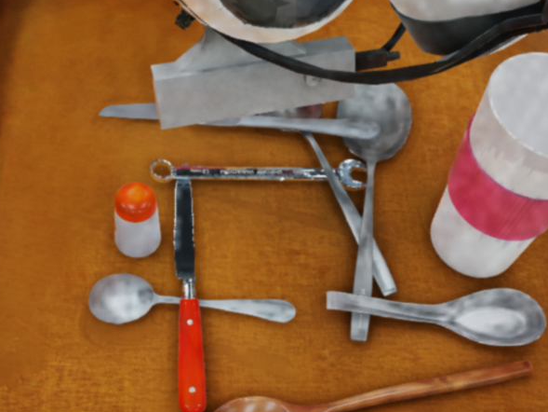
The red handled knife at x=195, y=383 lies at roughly 58 centimetres from the camera.
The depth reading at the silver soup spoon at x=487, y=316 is 65 centimetres.
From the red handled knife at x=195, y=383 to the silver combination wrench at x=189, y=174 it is 18 centimetres.
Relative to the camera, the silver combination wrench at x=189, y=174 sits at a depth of 69 centimetres.
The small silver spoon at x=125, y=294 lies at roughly 62 centimetres from the camera.
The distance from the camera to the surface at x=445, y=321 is 65 centimetres.
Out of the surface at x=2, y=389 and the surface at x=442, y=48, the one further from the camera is the surface at x=2, y=389.
